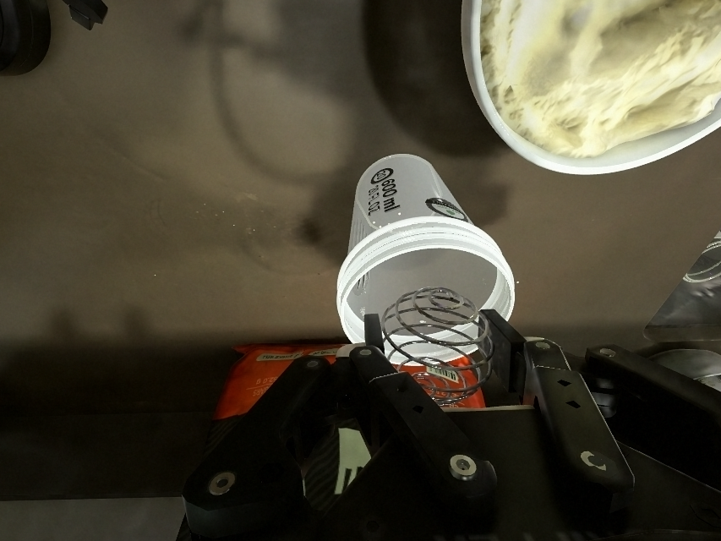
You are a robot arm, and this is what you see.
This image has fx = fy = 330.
Is the surface at (290, 14) more than 8 cm from where the picture was taken?
yes
Looking at this photo, what's the depth of the surface at (265, 63)? Reply in plain English.
21.4 cm or so.
Depth of the surface at (136, 105) from the viewer? Reply in plain English.
22.8 cm from the camera.
In three-dimensional space, how far apart are the surface at (265, 63) and the surface at (136, 105)? Reply in plain English.
About 9.6 cm.
Give me the difference in range between the surface at (136, 274) and the surface at (251, 520), the first being farther. Reply in plain English.
By about 25.7 cm.
how far is the surface at (136, 274) from the surface at (147, 90) in real life
Reply in plain English.
Roughly 17.7 cm in a straight line.
Give me the depth of the surface at (95, 144). Reply in plain English.
Depth: 24.4 cm.
Along the viewing direction, how far away is the surface at (147, 90)? Reply in plain English.
It's about 22.2 cm away.
